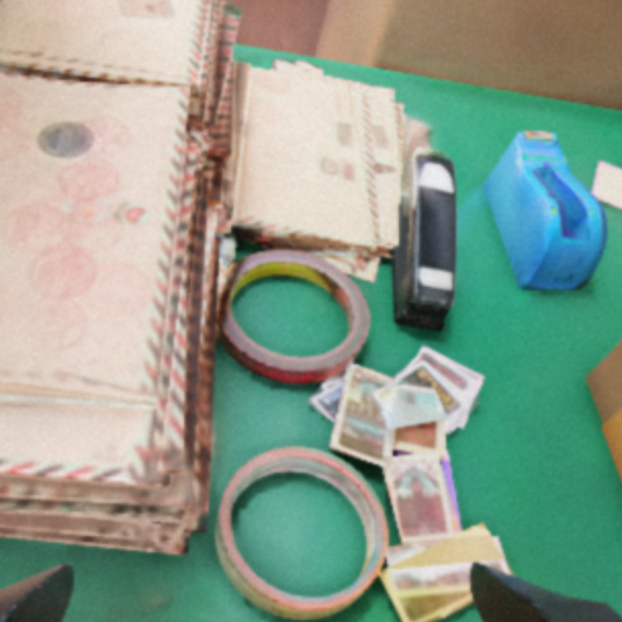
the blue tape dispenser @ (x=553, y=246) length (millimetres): 121
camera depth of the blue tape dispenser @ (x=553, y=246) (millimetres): 470
